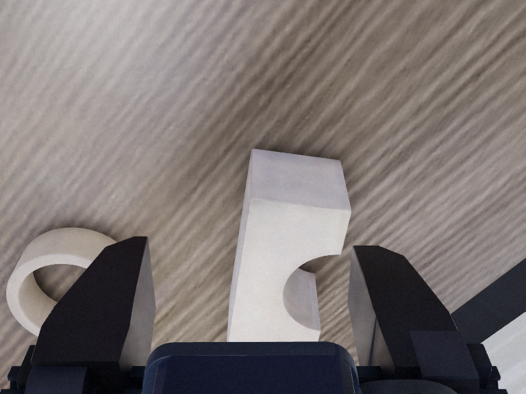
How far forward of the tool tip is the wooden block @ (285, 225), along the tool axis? about 1.6 cm
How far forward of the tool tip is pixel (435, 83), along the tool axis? about 4.5 cm
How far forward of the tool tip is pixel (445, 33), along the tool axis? about 4.5 cm
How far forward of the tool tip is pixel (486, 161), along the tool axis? about 4.5 cm
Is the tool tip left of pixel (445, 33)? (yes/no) yes
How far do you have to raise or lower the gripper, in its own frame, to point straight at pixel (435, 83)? up by 3.6 cm
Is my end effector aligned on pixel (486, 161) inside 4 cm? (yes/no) no
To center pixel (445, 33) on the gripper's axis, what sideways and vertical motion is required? right by 5.4 cm / up by 5.1 cm
